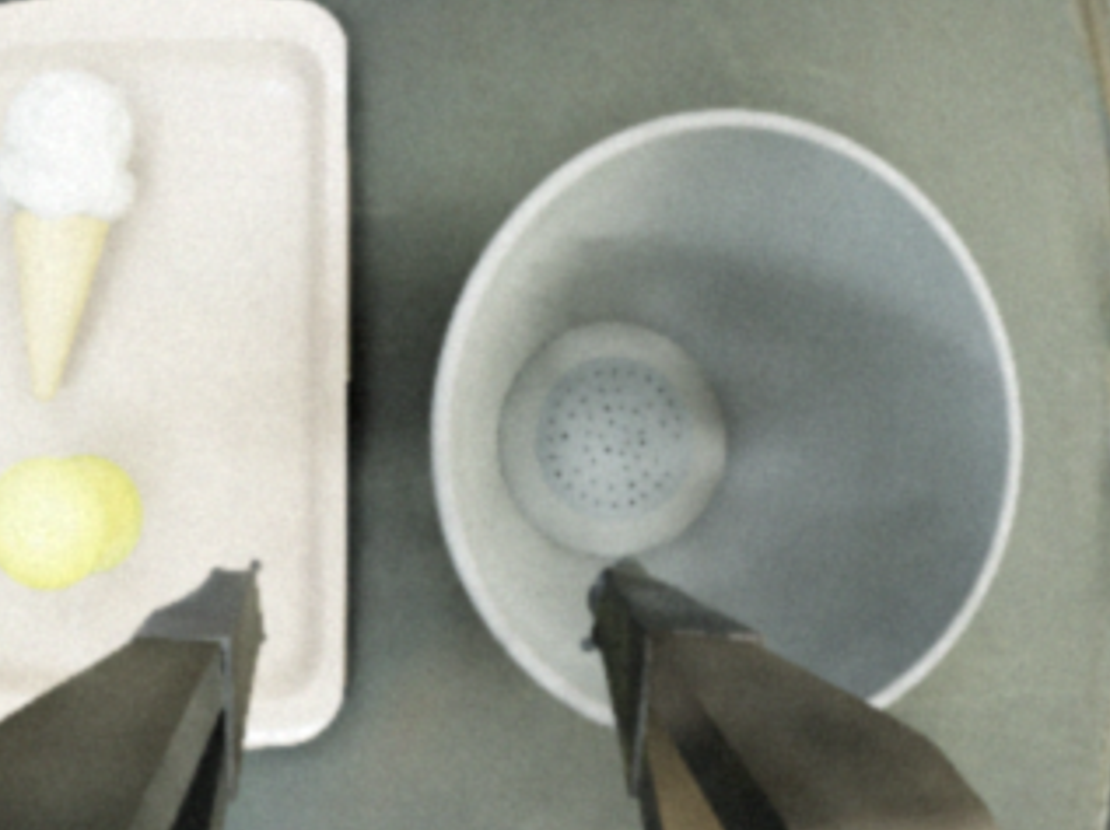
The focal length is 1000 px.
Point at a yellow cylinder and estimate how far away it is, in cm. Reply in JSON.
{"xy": [54, 516], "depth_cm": 22.7}
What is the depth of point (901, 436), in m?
0.221
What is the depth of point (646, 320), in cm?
28.6
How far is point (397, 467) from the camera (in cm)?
28.5
